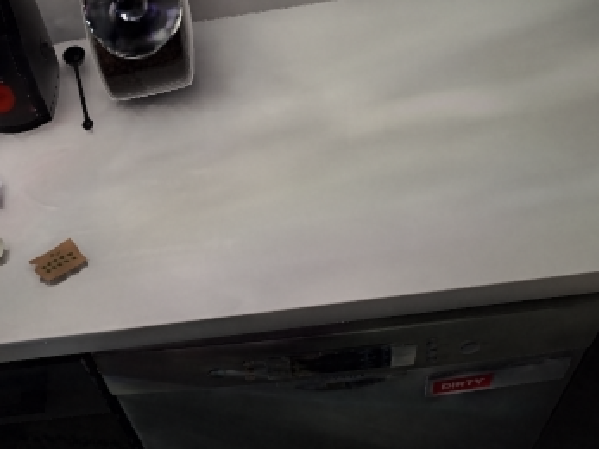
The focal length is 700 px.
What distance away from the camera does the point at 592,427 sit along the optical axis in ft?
3.715

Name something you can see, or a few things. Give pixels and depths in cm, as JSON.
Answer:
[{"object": "dishwasher door", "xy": [408, 398], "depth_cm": 94.5}]

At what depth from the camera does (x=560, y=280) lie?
0.808 meters

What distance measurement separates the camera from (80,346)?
31.19 inches

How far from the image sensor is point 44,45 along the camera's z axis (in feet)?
3.307

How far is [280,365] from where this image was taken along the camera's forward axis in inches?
33.19
